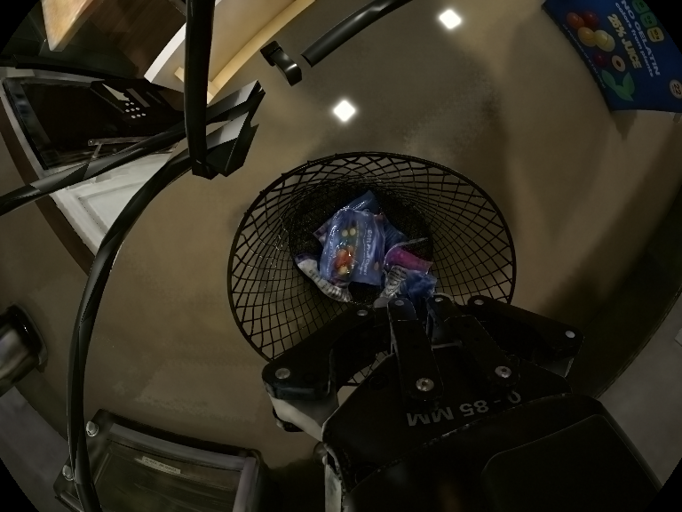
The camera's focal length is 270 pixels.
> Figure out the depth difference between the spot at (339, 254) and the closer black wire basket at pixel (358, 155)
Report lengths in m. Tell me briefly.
About 0.098 meters.
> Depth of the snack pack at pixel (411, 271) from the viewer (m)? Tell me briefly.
It's roughly 0.127 meters from the lens.
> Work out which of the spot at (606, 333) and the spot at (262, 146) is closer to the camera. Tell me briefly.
That would be the spot at (262, 146).
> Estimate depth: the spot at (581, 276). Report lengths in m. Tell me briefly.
Depth: 0.293 meters.
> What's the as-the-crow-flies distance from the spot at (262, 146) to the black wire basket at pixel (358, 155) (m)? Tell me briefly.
The distance is about 0.137 meters.
